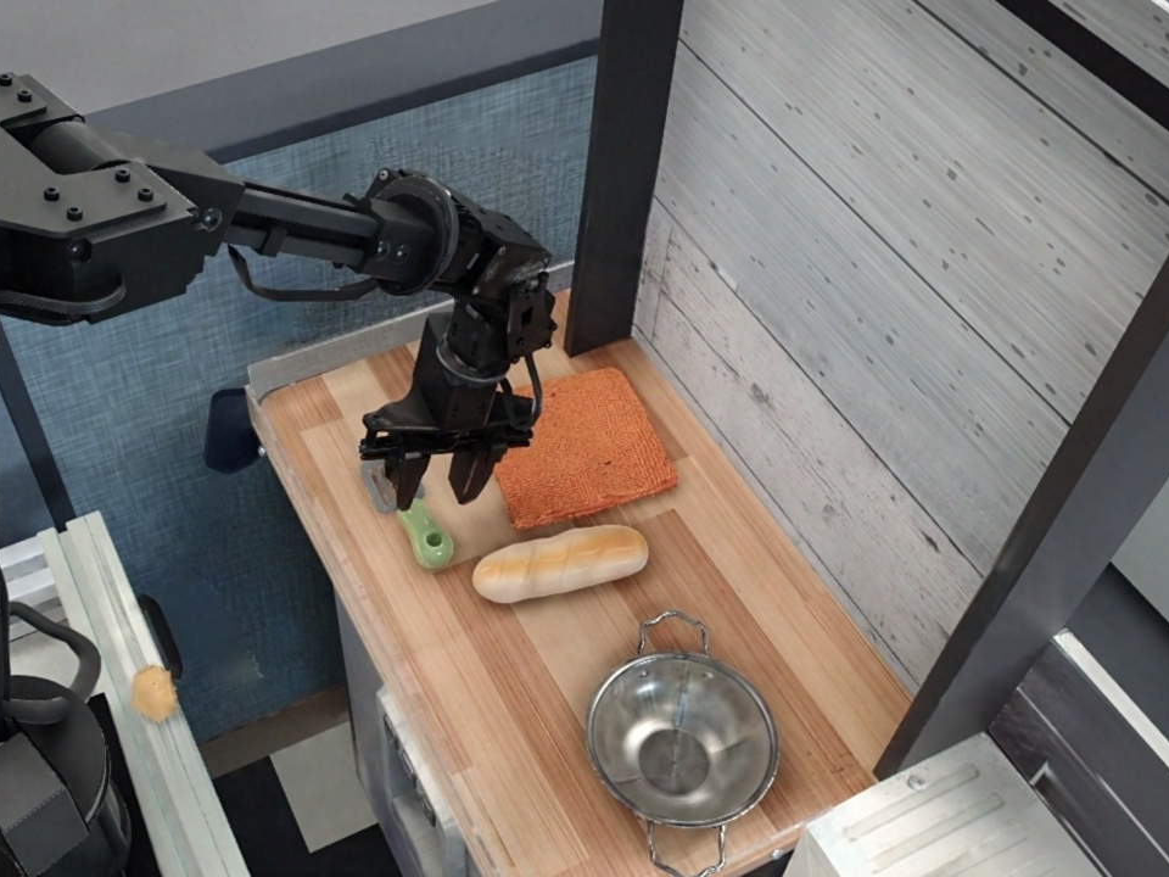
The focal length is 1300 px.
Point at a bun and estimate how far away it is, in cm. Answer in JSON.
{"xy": [538, 570], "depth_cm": 72.5}
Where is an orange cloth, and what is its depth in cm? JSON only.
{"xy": [586, 473], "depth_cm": 78.7}
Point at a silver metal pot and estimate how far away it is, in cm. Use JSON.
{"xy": [664, 748], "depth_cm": 68.2}
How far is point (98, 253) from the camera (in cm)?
37.2
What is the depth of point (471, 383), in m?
0.66
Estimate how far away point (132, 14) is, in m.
2.04
